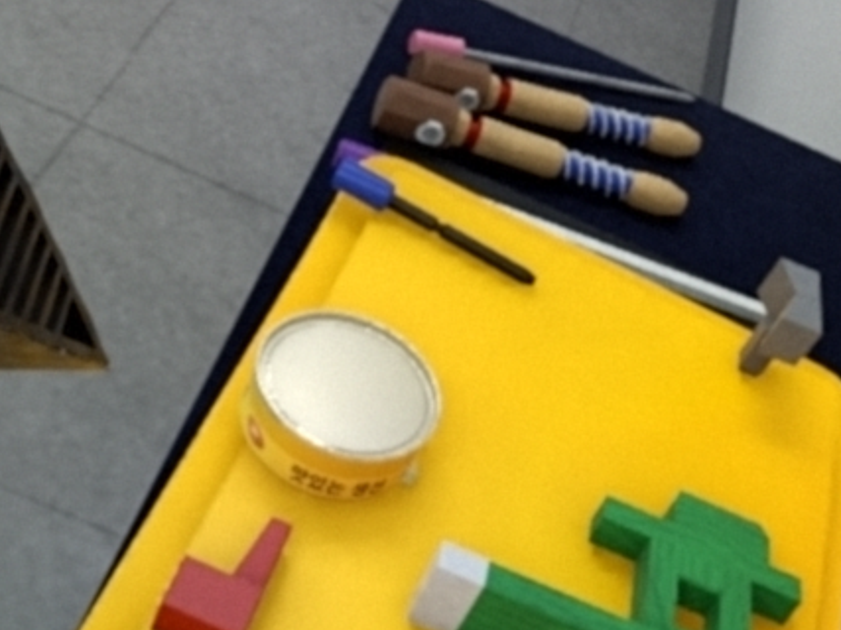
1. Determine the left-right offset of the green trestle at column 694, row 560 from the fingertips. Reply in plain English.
Probably 13.4 centimeters to the right.
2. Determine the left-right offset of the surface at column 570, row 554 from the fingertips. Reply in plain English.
Probably 8.5 centimeters to the right.
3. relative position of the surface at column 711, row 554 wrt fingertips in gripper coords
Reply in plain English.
It needs 14.2 centimeters to the right, 0.3 centimeters down and 37.2 centimeters forward.
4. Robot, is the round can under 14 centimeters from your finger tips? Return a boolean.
False
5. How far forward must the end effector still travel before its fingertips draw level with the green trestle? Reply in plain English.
About 36.5 centimeters.
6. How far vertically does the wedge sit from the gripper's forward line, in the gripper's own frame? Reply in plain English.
The wedge is 1.8 centimeters down.
